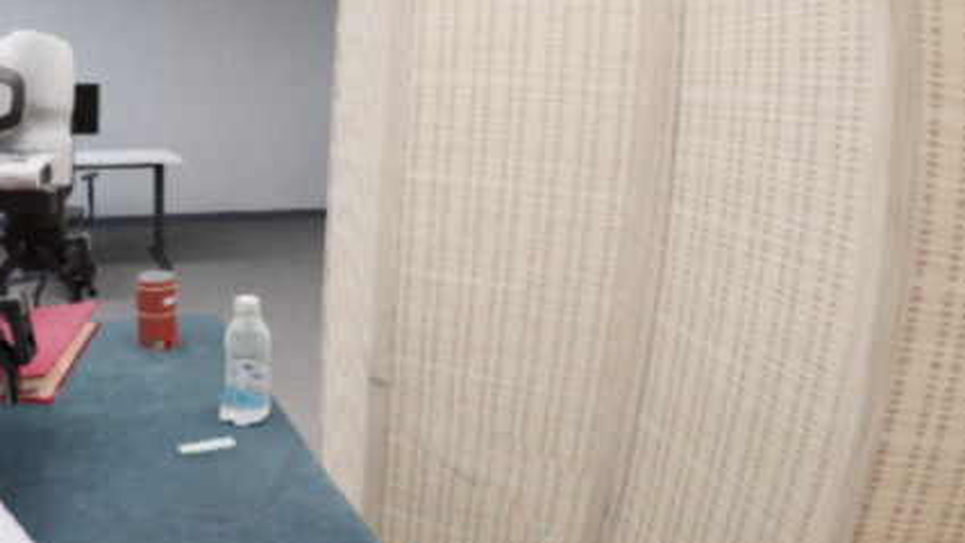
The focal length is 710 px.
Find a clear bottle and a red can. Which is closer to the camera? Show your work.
Clear bottle: pixel (246, 396), depth ≈ 85.8 cm
Red can: pixel (148, 323), depth ≈ 108.2 cm
Depths: 85.8 < 108.2
Closer: clear bottle
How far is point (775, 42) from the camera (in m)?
0.793
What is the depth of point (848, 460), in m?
0.663
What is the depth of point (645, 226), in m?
1.113
